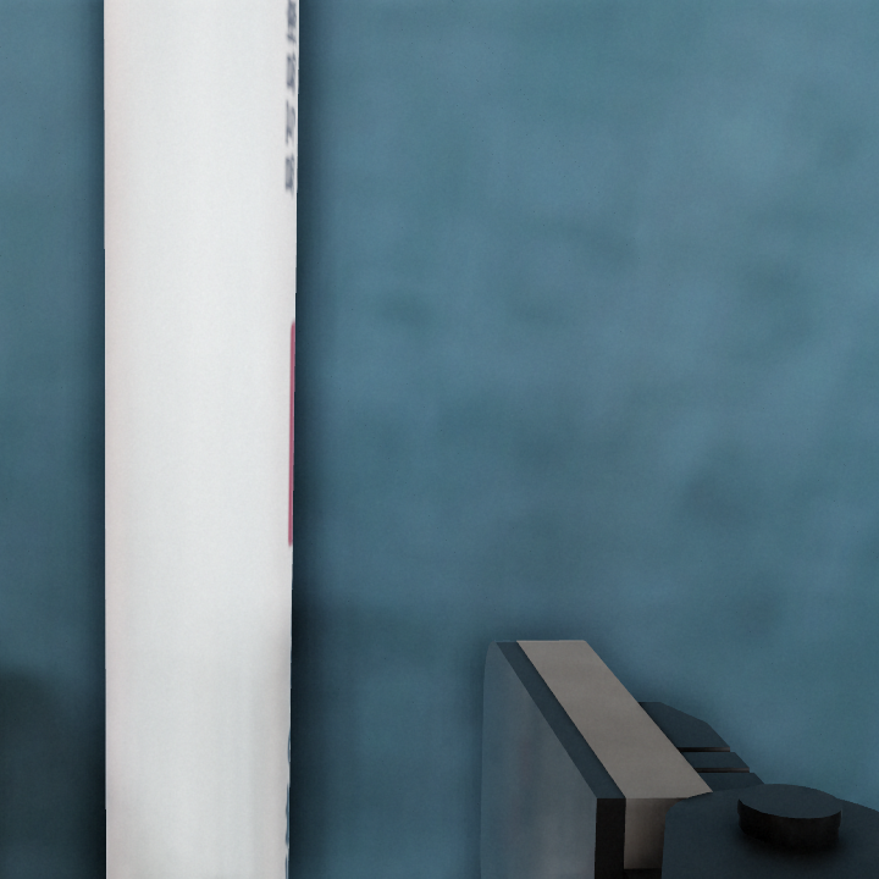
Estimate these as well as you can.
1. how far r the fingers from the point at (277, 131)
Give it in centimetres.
Around 4.8 cm
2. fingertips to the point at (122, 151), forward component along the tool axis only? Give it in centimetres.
Around 0.5 cm
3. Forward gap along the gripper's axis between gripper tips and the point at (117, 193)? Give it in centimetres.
Around 0.6 cm
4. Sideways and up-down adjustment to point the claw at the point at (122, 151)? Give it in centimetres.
Left 0.8 cm / up 4.6 cm
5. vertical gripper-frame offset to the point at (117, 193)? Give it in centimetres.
Up 4.3 cm
